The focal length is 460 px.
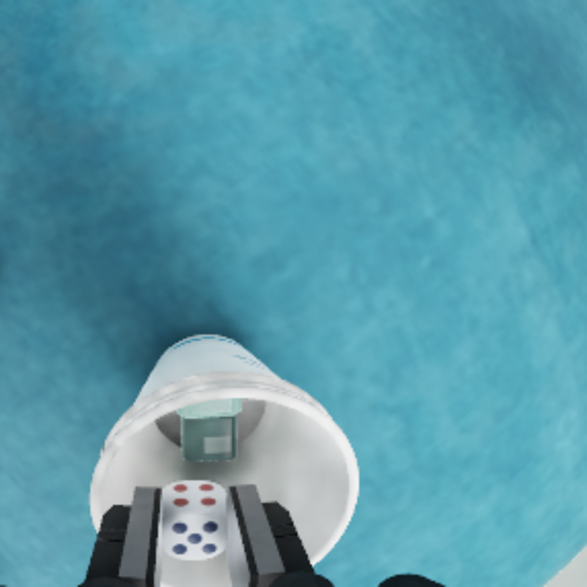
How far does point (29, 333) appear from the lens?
19.3cm

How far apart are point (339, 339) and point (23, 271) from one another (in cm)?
15.5

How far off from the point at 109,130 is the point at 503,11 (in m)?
0.243

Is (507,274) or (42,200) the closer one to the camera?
(42,200)

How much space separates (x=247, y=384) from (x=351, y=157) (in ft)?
0.454

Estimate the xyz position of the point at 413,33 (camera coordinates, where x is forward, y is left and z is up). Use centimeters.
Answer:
(21.8, -7.2, 13.3)

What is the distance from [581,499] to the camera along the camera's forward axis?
31.0cm

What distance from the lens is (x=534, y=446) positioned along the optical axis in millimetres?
280

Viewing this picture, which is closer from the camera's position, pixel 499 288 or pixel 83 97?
pixel 83 97

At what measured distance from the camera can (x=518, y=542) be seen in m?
0.296

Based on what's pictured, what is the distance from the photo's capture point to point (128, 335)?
8.04 inches

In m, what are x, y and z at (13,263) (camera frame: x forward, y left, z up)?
(0.186, 0.128, 0.010)

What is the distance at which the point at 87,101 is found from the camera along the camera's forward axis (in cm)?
18.3

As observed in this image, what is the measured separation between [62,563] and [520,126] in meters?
0.360

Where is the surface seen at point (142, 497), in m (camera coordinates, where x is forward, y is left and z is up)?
(0.100, 0.033, -0.050)

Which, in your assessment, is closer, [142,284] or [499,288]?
[142,284]

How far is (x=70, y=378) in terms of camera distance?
201 mm

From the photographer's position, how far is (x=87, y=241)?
0.193 meters

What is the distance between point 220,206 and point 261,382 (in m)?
0.108

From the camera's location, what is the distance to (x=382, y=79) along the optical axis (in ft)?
0.711

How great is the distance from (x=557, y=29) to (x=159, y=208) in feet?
0.918
